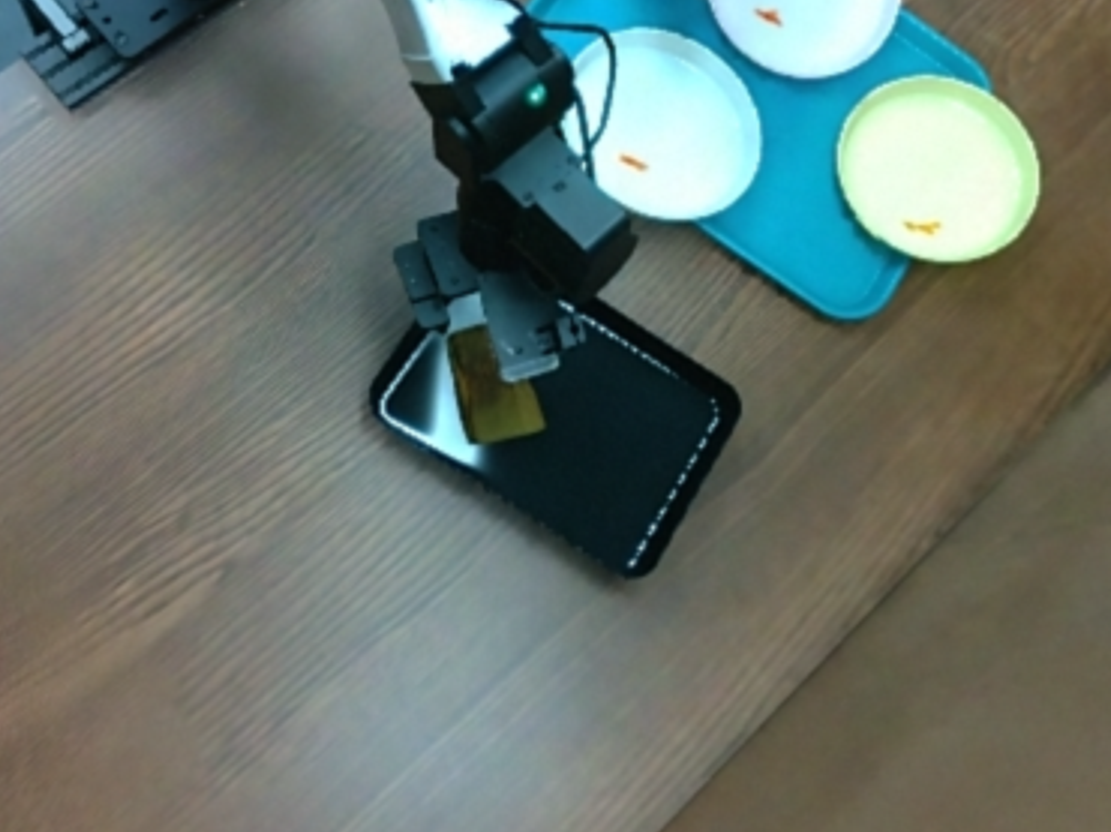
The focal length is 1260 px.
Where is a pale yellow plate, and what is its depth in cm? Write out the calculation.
Pixel: (926, 142)
Edge pixels: (837, 168), (1038, 168)
Span in the image = 1038 − 837 = 201 px
Actual span ≈ 18.3 cm
Depth = focal length × actual span / span in the image = 1260 × 18.3 / 201 = 114.7 cm
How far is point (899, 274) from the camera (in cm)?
113.1
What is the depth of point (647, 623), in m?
1.038
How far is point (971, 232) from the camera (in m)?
1.144
